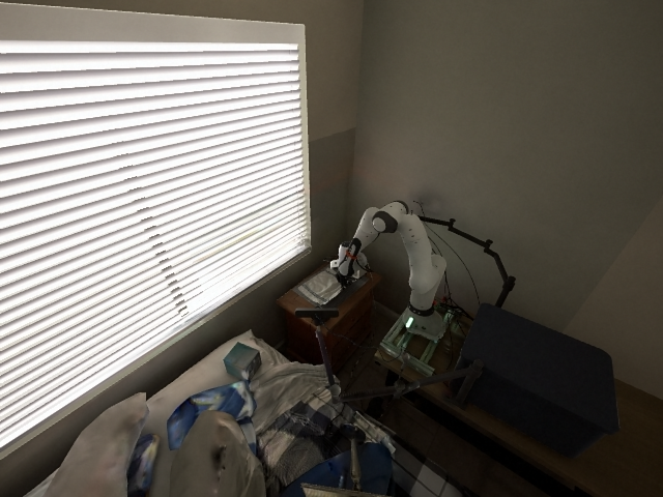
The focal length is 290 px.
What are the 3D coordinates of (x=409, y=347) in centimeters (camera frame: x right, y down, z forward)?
(40.3, 51.0, 150.6)

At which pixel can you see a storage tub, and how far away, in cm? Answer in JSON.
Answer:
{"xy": [559, 385], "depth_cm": 106.7}

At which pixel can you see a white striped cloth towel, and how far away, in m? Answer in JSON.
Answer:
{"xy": [322, 290], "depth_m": 1.968}

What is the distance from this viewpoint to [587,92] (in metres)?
1.233

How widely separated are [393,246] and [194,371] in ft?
5.084

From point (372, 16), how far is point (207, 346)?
208.4cm

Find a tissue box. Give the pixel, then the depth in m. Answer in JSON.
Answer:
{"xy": [238, 364], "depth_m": 1.353}

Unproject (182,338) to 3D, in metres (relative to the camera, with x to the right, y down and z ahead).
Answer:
(-0.771, 0.465, 1.515)

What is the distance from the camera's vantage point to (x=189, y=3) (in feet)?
3.258

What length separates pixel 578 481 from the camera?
41.53 inches

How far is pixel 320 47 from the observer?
59.25 inches

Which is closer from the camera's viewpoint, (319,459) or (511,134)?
(319,459)

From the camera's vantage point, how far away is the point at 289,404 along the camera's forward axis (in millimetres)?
1302

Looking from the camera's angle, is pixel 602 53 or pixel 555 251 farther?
pixel 555 251

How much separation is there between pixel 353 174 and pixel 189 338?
5.014 ft

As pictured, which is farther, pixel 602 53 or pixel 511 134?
pixel 511 134

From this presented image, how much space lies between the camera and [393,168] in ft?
6.449

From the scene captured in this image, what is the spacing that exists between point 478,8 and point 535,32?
0.277 m

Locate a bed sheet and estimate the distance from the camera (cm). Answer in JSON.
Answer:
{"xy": [267, 398], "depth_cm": 133.4}

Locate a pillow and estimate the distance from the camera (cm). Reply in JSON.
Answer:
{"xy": [88, 461], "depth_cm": 98.3}

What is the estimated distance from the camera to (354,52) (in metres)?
1.718

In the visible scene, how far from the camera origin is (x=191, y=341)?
156.8 cm
